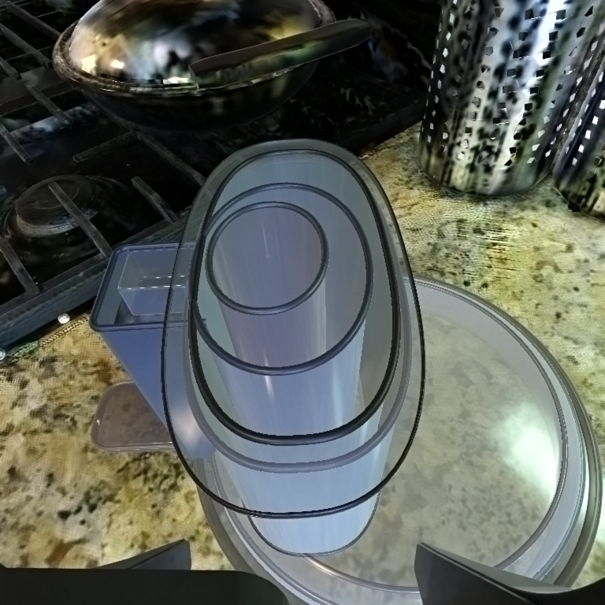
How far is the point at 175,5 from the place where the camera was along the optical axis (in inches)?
14.60

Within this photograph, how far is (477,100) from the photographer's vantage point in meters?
0.430

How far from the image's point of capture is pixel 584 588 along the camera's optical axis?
0.209 ft

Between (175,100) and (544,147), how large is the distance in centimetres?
30.0

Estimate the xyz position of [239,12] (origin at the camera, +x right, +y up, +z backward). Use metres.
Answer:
(-0.054, 0.247, -0.369)

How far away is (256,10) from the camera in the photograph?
0.374m

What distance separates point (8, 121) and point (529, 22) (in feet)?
1.684

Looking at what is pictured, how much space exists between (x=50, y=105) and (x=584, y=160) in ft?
1.755

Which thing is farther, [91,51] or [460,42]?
[91,51]

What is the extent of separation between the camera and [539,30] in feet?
0.912

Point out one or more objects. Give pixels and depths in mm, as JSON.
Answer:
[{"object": "steel utensil holder", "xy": [474, 159], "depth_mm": 355}, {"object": "stove grate", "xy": [88, 281], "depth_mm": 319}, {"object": "pan", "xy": [245, 66], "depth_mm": 287}]

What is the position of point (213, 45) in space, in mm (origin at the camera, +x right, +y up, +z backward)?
(-72, 209, -351)

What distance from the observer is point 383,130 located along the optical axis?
17.86 inches

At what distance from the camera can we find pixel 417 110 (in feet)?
1.558

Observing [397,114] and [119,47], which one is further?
[397,114]

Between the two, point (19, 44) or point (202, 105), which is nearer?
point (202, 105)

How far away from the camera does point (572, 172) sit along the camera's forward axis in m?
0.356

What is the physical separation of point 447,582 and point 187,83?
1.208 feet
